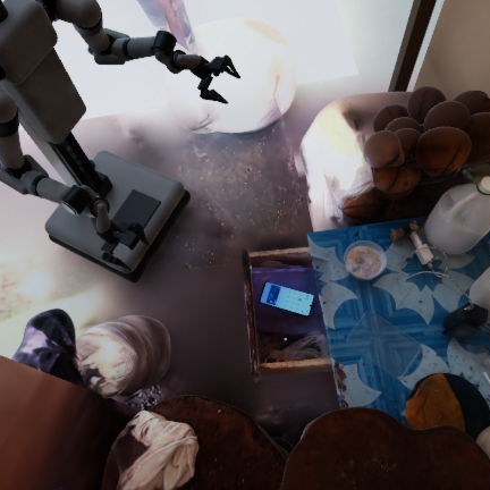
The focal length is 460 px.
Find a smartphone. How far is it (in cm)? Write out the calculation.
Pixel: (277, 294)
Edges: (262, 292), (311, 306)
Apparent size = √((311 - 262)² + (306 - 292)²) = 51 px
Real size ≈ 15.5 cm
Depth = focal length · real size / apparent size = 460 · 15.5 / 51 = 139.8 cm
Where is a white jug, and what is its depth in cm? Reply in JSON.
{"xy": [463, 214], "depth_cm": 119.5}
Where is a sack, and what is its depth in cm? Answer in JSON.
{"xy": [123, 372], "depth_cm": 129.1}
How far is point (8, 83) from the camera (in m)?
1.264
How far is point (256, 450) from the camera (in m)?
1.176
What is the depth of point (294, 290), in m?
1.422
